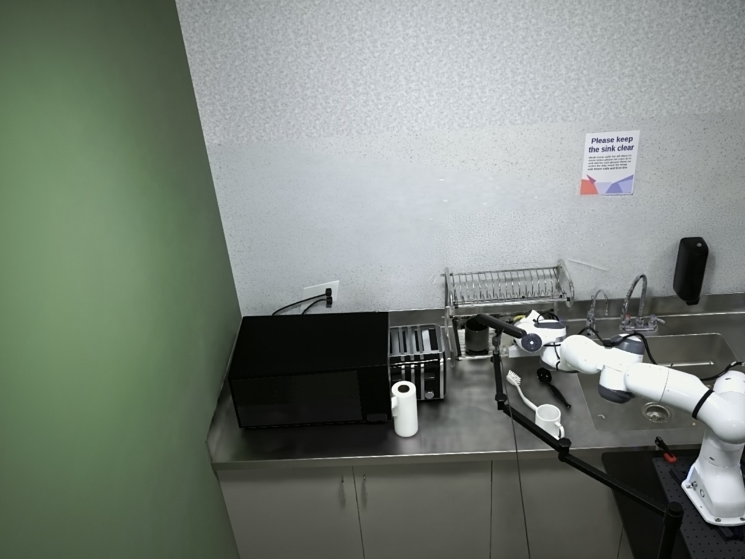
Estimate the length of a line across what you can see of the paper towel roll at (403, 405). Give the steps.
True size ≈ 20.8 cm
Endpoints: (402, 380), (405, 436)
Size in the image = √((405 − 402)² + (436 − 380)²) = 56 px
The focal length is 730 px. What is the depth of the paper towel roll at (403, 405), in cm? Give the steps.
Distance = focal length × true size ÷ size in the image = 730 × 20.8 ÷ 56 = 271.1 cm
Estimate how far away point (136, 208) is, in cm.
202.2
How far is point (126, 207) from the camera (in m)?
1.952
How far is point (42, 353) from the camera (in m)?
1.477
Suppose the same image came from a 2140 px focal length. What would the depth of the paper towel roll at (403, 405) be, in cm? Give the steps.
Distance = focal length × true size ÷ size in the image = 2140 × 20.8 ÷ 56 = 794.9 cm
